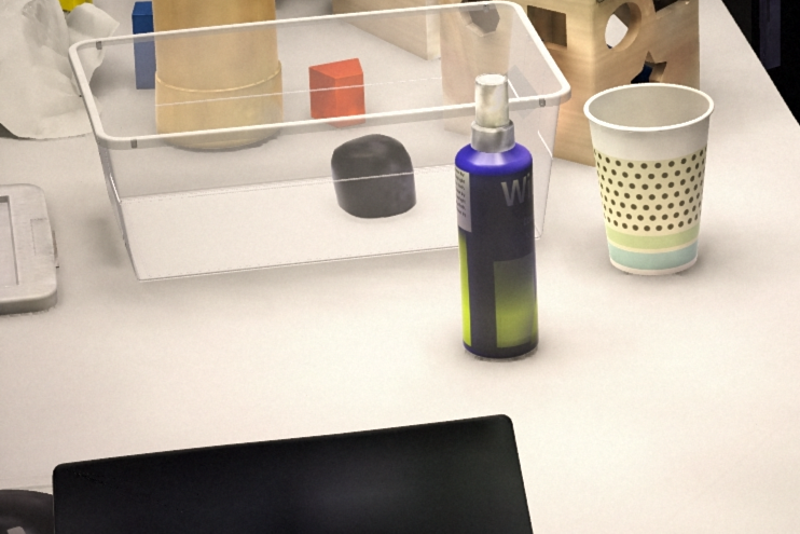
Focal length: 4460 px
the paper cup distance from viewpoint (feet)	10
